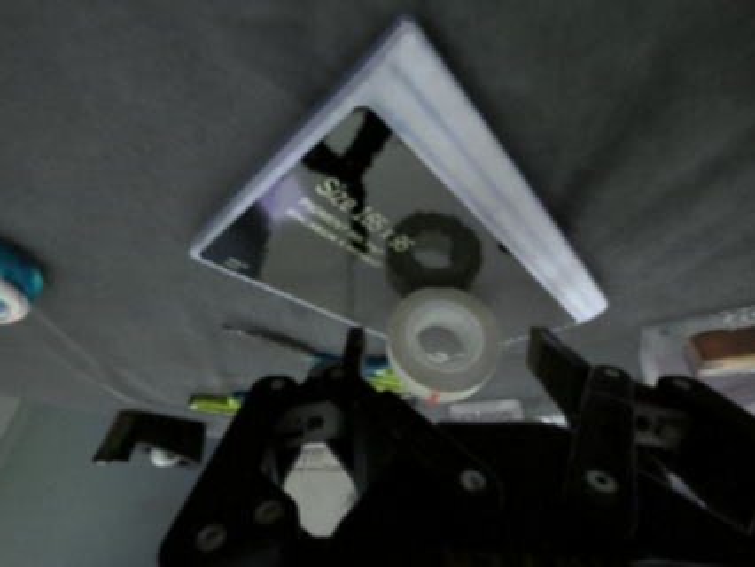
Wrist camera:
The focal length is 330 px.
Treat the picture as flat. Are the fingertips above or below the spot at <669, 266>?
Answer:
Below
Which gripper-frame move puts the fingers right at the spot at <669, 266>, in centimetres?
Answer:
Right 12.8 centimeters; up 3.0 centimeters; forward 2.6 centimeters
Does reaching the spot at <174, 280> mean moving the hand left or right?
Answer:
Left
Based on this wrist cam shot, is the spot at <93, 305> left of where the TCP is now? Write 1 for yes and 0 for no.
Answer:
1
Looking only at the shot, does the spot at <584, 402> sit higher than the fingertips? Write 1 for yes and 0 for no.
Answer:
0
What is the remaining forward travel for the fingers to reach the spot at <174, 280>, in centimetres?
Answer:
Roughly 3.0 centimeters
